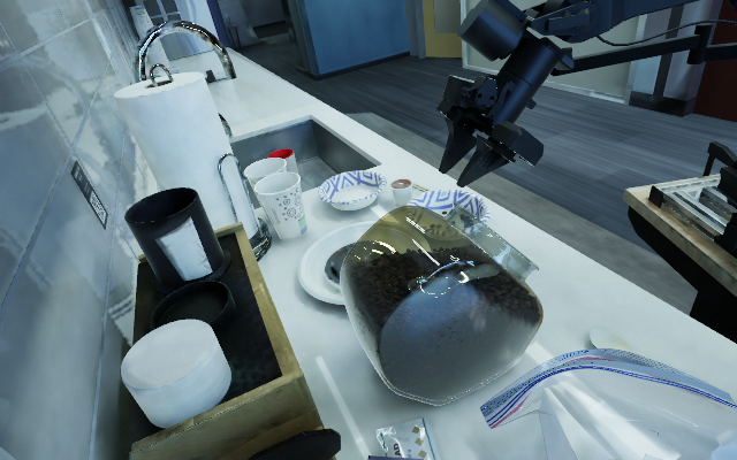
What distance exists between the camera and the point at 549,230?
6.951 feet

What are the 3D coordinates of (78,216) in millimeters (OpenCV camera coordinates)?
(-293, -13, 421)

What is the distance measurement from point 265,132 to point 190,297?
1145 millimetres

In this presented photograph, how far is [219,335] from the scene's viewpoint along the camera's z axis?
1.167 feet

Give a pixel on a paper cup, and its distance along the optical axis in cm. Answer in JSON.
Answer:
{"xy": [289, 206], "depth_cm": 77.3}

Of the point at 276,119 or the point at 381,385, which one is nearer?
the point at 381,385

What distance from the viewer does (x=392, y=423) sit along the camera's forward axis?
1.551 feet

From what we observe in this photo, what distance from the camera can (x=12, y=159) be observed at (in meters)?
0.326

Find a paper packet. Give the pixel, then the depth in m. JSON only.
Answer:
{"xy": [417, 441], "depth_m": 0.446}

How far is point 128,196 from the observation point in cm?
68.7

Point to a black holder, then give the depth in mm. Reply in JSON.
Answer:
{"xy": [191, 240], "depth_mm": 395}

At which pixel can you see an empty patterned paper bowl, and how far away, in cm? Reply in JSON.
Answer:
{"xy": [341, 196], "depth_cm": 94.0}

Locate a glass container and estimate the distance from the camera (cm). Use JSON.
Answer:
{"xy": [403, 300], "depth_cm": 39.1}

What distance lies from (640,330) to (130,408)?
56.2 cm

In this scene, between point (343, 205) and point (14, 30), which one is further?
point (343, 205)

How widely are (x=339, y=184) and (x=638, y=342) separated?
0.639 metres

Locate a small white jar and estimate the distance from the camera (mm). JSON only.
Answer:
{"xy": [187, 353], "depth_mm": 286}

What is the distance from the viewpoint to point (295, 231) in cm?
80.9

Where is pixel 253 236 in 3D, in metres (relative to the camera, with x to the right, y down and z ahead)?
(-0.216, 0.012, 0.786)

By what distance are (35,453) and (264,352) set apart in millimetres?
148

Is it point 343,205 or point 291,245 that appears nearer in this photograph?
point 291,245

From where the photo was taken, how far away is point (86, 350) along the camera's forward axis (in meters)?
0.323

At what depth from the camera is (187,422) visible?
0.281 metres
